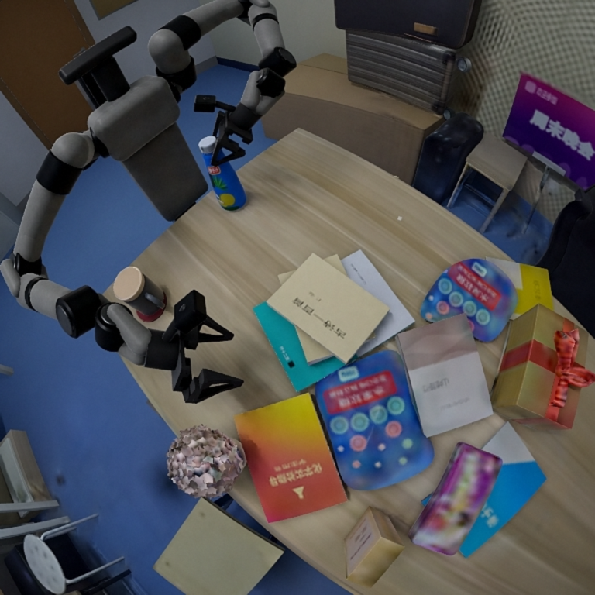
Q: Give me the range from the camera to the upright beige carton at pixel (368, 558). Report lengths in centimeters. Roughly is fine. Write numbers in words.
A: Twenty-nine centimetres
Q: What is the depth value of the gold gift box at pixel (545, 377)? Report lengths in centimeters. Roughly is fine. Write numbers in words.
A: Thirty-nine centimetres
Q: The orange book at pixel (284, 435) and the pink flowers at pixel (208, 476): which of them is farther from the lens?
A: The orange book
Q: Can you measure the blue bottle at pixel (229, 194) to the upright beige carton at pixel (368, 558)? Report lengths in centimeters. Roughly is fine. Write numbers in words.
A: Seventy-eight centimetres
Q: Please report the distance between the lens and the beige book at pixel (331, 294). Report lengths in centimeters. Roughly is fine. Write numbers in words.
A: Fifty-six centimetres
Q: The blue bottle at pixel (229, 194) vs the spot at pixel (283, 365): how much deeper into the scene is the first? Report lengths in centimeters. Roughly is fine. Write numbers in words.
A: Thirteen centimetres
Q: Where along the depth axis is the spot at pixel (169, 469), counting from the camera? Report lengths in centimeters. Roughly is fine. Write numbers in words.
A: Thirty-eight centimetres
